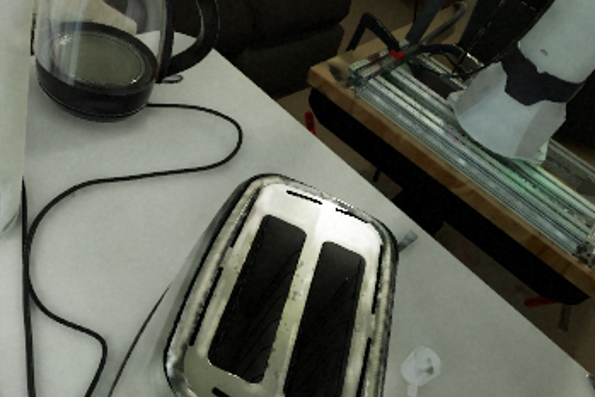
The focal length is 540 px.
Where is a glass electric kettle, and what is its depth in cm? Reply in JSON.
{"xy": [115, 33], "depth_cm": 58.6}
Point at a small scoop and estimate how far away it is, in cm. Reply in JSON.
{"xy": [420, 360], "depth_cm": 59.0}
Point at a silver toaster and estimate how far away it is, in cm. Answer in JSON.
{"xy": [277, 268], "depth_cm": 44.5}
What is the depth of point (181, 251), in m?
0.59
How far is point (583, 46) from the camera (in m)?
0.74
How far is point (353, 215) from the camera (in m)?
0.43
